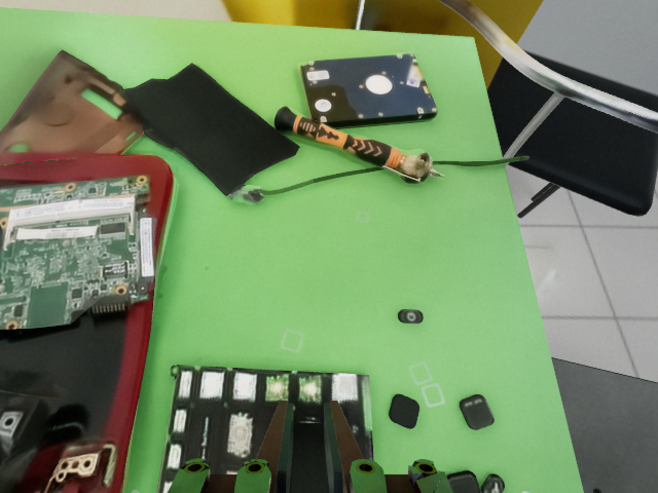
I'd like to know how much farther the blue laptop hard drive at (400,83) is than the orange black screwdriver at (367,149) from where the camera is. About 0.040 meters.
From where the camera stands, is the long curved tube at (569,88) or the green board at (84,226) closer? The green board.
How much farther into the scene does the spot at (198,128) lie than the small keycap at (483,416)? About 0.063 meters.
